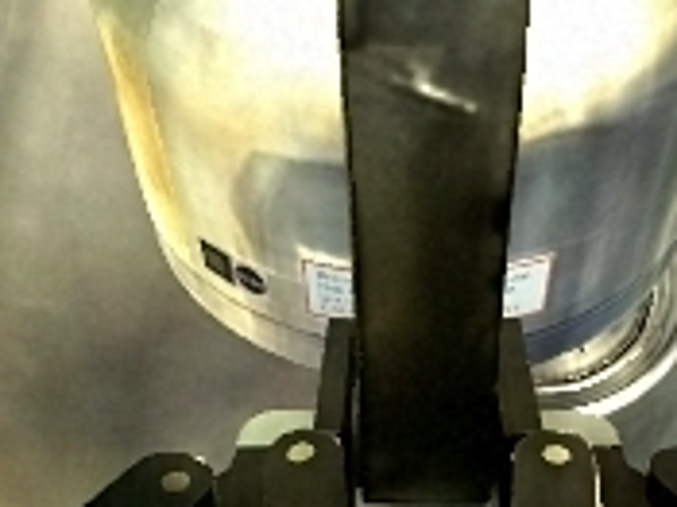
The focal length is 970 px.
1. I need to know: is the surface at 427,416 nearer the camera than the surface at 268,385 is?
yes
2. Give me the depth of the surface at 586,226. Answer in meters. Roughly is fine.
0.21
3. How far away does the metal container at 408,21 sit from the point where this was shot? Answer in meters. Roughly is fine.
0.12
